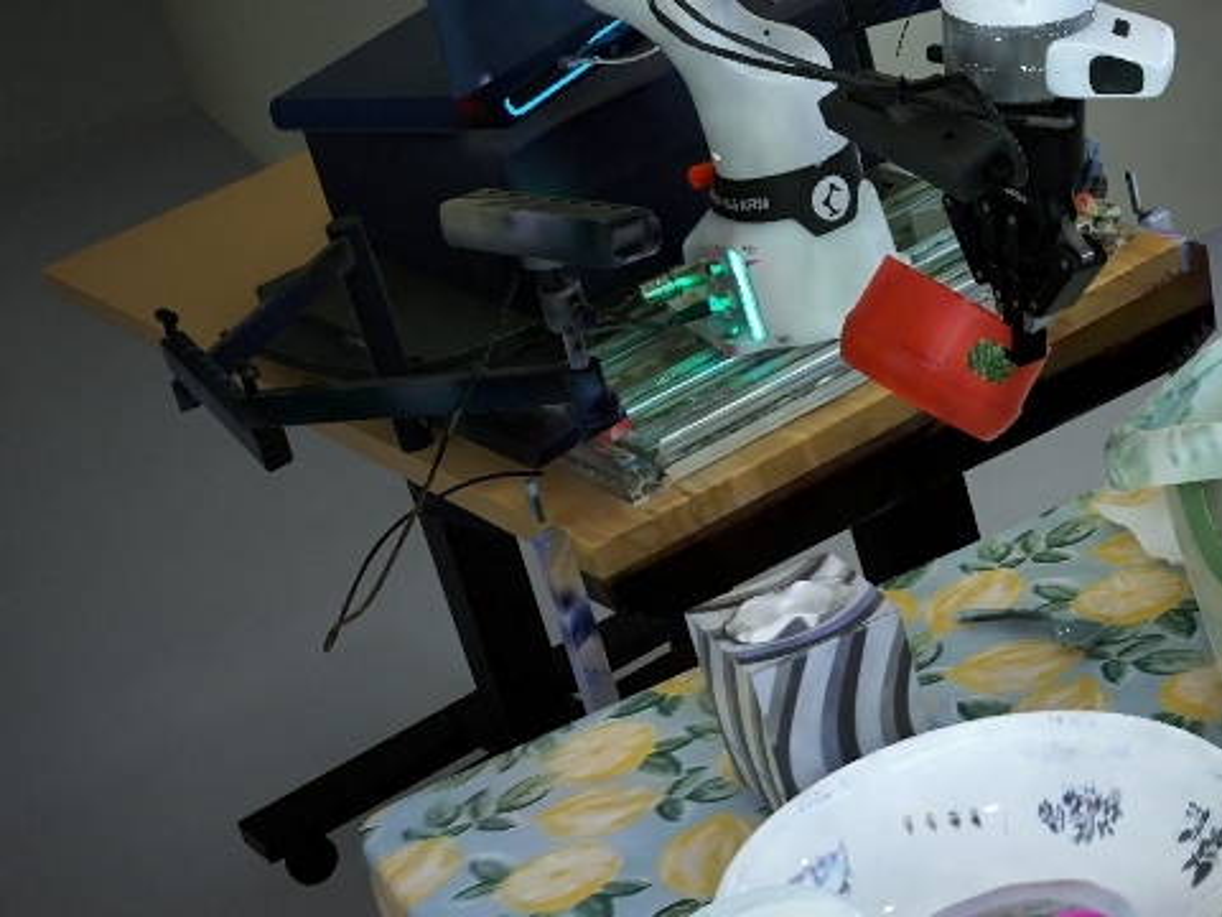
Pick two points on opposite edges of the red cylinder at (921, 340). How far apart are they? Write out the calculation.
Actual size ≈ 11.8 cm
Opposite edges: (856, 303), (1025, 399)
Size in the image = sqrt((1025 - 856)^2 + (399 - 303)^2) = 194 px
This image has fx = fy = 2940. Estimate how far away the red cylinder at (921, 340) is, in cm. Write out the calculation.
Depth = focal length * actual size / size in the image = 2940 * 11.8 / 194 = 178.8 cm
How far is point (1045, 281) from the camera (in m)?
1.753
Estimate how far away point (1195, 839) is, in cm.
174.4
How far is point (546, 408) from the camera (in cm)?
239.3
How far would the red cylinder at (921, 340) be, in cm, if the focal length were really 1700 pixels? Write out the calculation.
Depth = focal length * actual size / size in the image = 1700 * 11.8 / 194 = 103.4 cm
